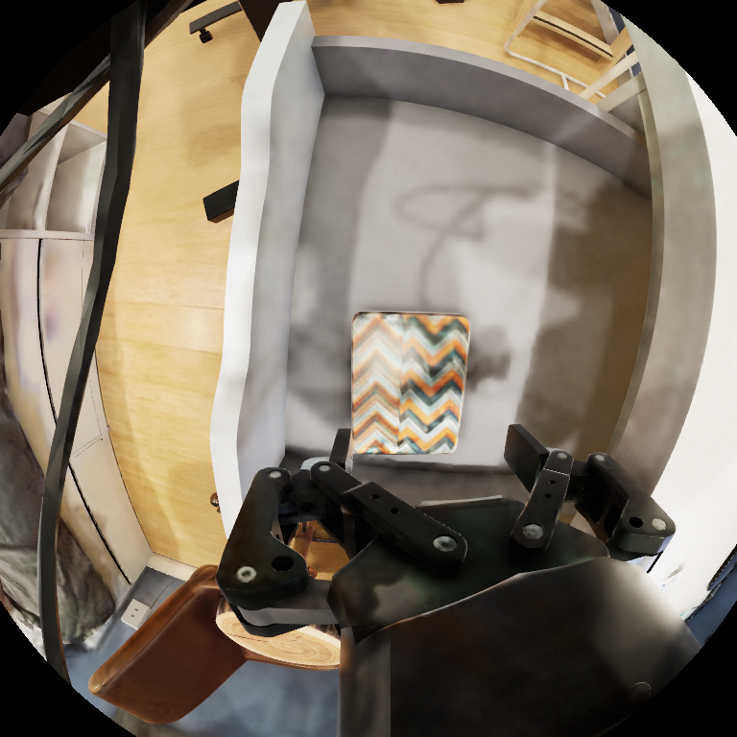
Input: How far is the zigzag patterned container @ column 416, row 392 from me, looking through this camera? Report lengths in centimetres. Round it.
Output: About 21 centimeters from the camera.
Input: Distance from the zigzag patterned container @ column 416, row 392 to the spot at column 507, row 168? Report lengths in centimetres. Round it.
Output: Best guess: 18 centimeters.
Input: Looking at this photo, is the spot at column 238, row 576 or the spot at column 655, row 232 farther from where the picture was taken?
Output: Probably the spot at column 655, row 232.
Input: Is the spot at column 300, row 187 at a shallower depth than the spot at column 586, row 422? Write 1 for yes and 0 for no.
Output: 1
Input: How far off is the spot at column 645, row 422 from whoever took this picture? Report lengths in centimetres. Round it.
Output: That's 10 centimeters.
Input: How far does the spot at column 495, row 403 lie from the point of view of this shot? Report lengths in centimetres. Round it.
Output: Roughly 22 centimeters.
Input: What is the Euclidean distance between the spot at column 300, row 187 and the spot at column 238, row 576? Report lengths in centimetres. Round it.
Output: 21 centimeters or so.
